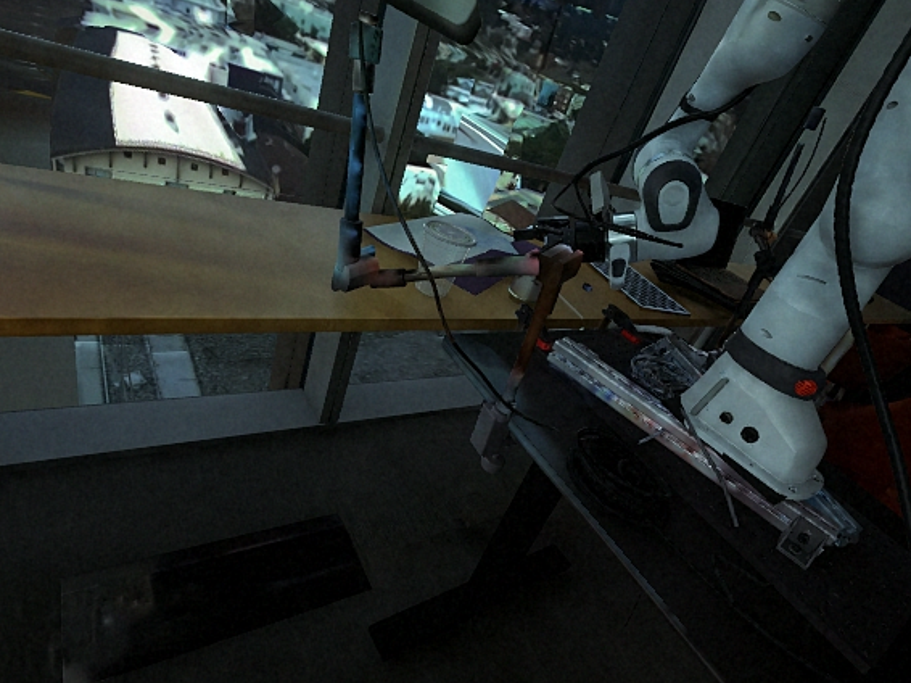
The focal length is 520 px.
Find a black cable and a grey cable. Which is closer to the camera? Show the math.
Black cable: at (631, 503), depth ≈ 59.6 cm
Grey cable: at (678, 387), depth ≈ 89.3 cm
Depths: 59.6 < 89.3
Closer to the camera: black cable
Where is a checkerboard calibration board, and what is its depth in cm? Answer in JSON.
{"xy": [636, 295], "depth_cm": 135.8}
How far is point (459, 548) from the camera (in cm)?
143.1
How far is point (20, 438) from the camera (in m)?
1.231
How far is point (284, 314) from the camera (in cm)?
74.3
